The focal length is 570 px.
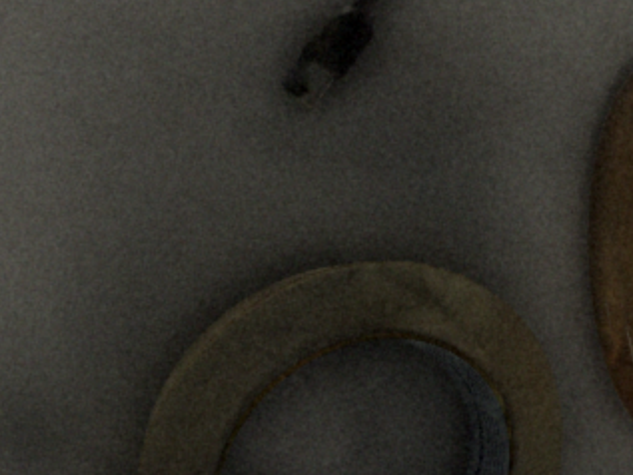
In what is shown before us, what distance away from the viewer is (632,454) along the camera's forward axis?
18.5 centimetres

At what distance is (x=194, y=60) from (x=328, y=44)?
0.130ft

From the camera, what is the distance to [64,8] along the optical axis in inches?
5.82

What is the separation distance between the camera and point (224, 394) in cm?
12.8

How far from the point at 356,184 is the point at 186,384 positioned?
0.245ft

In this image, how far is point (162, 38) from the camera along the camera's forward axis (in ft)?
0.51

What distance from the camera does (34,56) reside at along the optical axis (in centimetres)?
14.5

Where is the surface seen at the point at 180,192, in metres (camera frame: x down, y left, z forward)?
(-0.012, 0.037, 0.153)

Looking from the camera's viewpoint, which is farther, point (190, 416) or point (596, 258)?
point (596, 258)

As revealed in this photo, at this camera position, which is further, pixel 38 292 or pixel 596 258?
pixel 596 258

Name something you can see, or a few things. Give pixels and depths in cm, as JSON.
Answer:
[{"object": "cream tape roll", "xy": [454, 314], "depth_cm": 14.4}]

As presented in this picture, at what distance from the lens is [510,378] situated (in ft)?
0.48

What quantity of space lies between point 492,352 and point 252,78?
0.10 metres

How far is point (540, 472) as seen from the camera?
0.486ft

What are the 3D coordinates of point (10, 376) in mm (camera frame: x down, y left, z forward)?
(41, 80, 137)

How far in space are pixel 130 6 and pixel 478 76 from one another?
11.5 centimetres

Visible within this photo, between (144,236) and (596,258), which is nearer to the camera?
(144,236)

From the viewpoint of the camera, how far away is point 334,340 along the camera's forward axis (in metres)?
0.14
